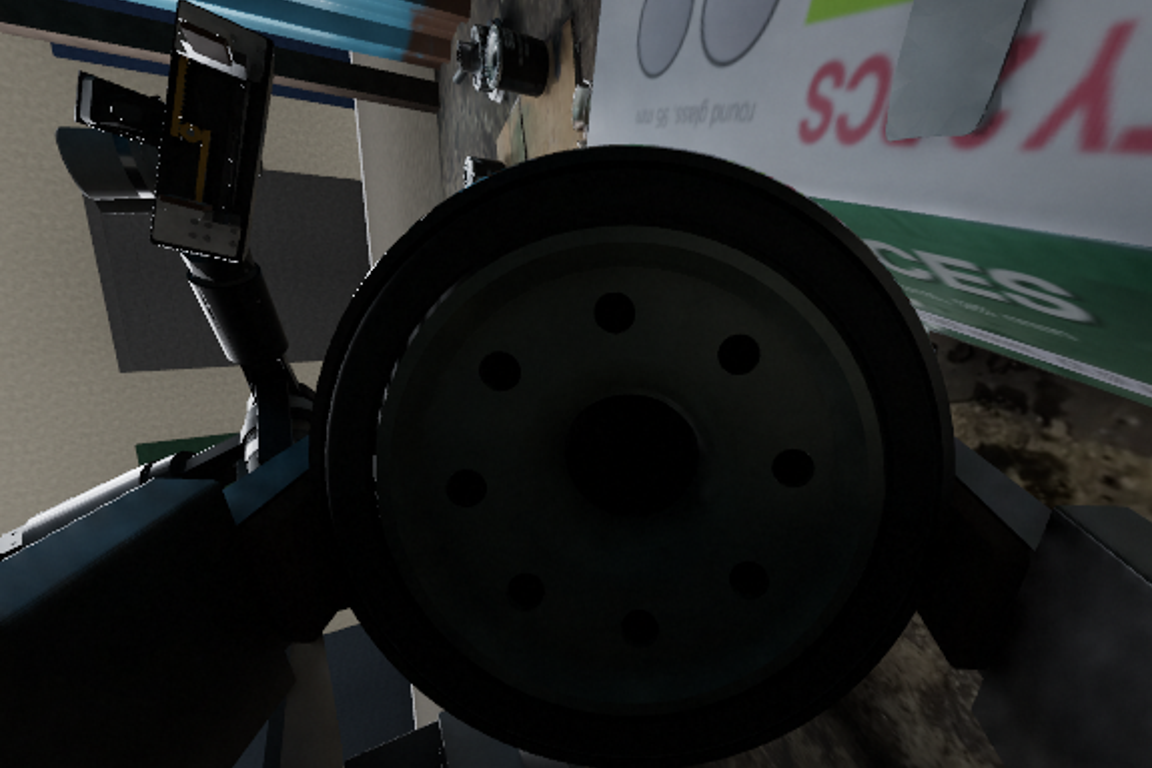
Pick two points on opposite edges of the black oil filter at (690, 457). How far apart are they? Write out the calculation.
Physical span ≈ 6.6 cm
Edge pixels: (308, 457), (955, 457)
Span in pixels = 955 - 308 = 647 px
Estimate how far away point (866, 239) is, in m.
0.142
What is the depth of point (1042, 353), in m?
0.162
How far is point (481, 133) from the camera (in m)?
0.907
